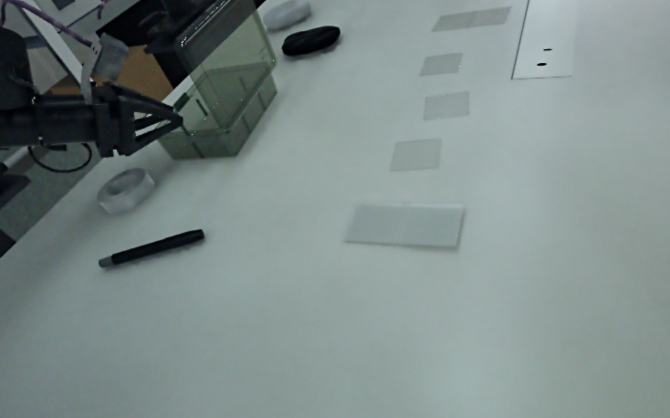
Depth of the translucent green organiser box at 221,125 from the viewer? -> I'd estimate 50.9cm.
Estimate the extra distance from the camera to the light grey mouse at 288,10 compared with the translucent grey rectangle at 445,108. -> Around 31.7cm deeper.
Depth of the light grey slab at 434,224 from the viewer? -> About 37.9cm from the camera.
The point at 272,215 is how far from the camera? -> Roughly 46.0cm from the viewpoint.
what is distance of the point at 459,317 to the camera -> It's roughly 32.1cm from the lens.
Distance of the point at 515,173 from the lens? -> The depth is 40.5cm.
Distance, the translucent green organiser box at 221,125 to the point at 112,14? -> I get 177.1cm.
